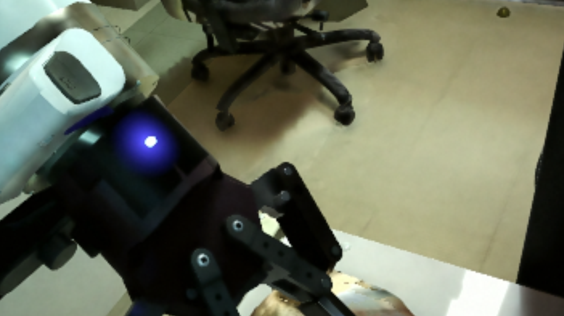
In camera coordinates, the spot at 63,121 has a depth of 9 inches.
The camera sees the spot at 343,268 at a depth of 23 inches.
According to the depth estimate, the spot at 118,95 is 11 inches from the camera.
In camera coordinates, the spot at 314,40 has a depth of 87 inches.
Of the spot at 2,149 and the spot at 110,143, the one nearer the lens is the spot at 2,149.
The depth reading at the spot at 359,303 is 19 inches.
